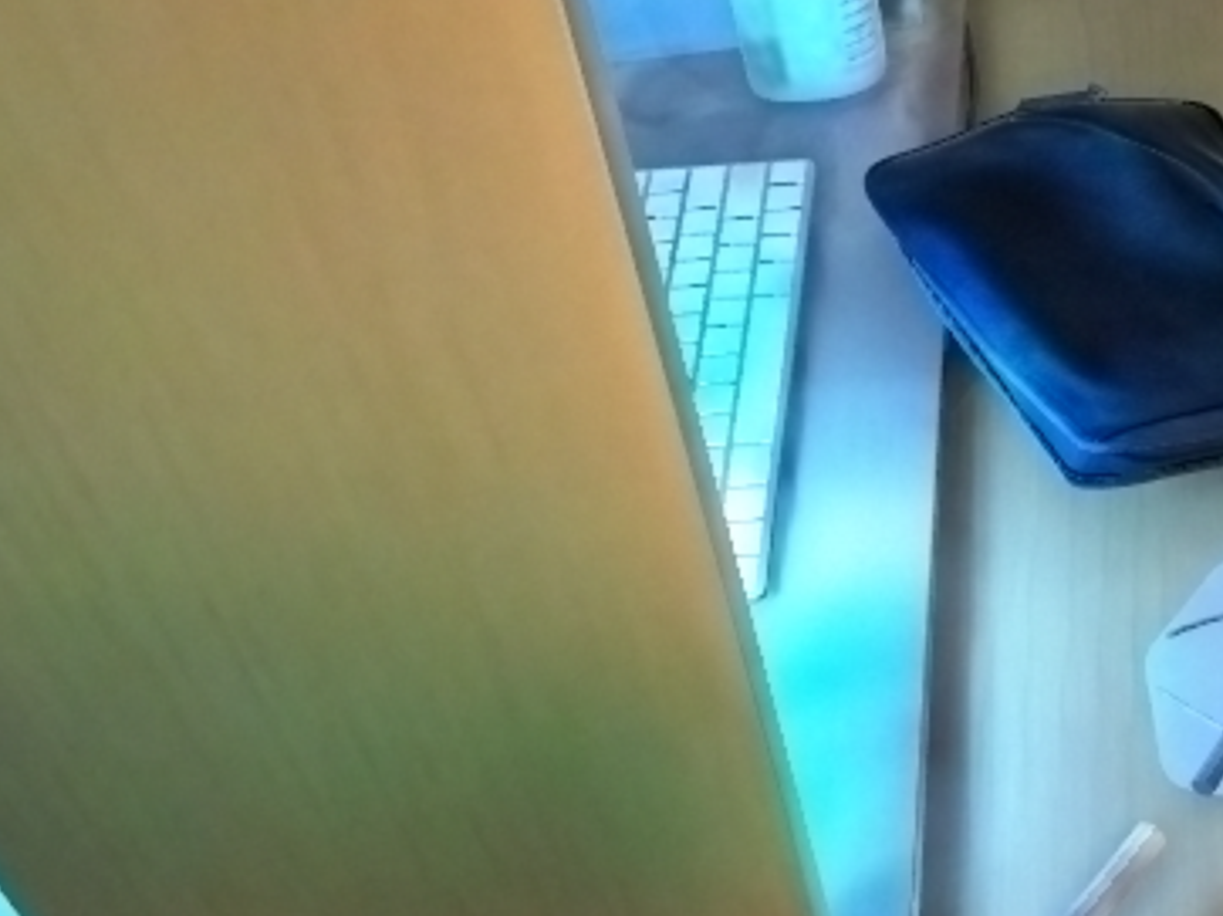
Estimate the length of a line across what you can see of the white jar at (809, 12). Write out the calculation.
Physical size ≈ 6.5 cm
Edges: (737, 26), (877, 0)
Apparent size = √((877 - 737)² + (26 - 0)²) = 142 px
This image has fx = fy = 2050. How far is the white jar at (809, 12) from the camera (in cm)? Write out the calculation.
Distance = focal length · physical size / apparent size = 2050 · 6.5 / 142 = 93.8 cm
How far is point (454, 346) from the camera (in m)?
0.421
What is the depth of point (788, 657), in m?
0.729
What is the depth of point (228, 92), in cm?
38.3
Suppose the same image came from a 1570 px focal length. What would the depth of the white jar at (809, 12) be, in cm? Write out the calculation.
Distance = focal length · physical size / apparent size = 1570 · 6.5 / 142 = 71.9 cm
